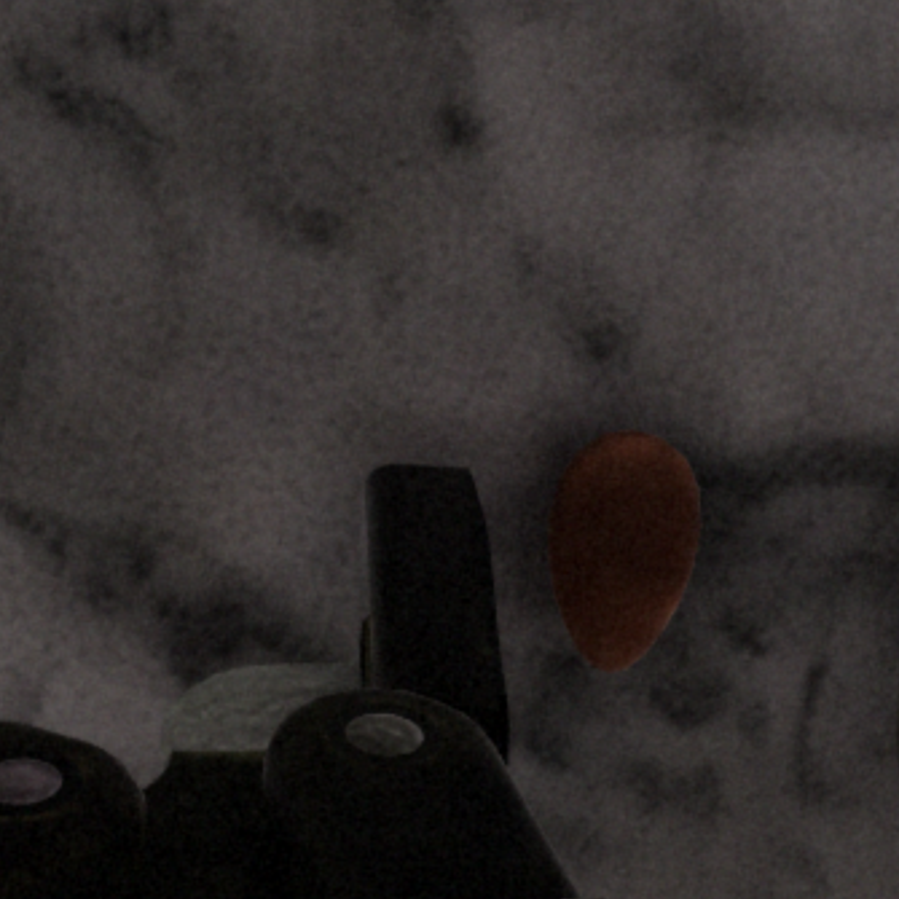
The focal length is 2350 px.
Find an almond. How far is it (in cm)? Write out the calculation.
Pixel: (605, 578)
Edge pixels: (548, 551), (697, 551)
Size in the image = 697 - 548 = 149 px
Actual size: about 1.1 cm
Distance from the camera = focal length * actual size / size in the image = 2350 * 1.1 / 149 = 17.3 cm
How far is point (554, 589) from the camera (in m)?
0.178
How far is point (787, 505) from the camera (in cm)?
18.1
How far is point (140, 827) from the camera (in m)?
0.114
